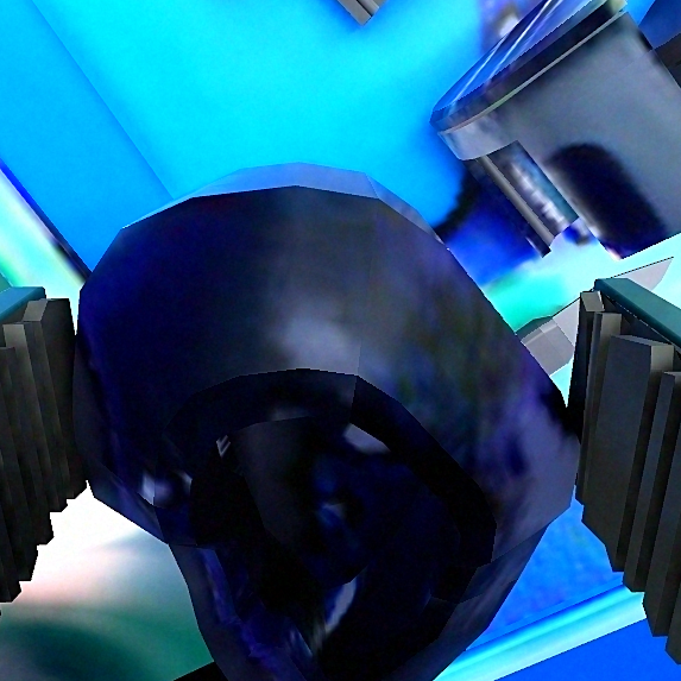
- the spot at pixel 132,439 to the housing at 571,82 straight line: 12 centimetres
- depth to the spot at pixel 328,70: 18 centimetres
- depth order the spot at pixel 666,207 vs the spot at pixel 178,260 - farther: the spot at pixel 666,207
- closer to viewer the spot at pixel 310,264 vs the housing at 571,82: the spot at pixel 310,264
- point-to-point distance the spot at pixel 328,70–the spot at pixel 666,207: 10 centimetres
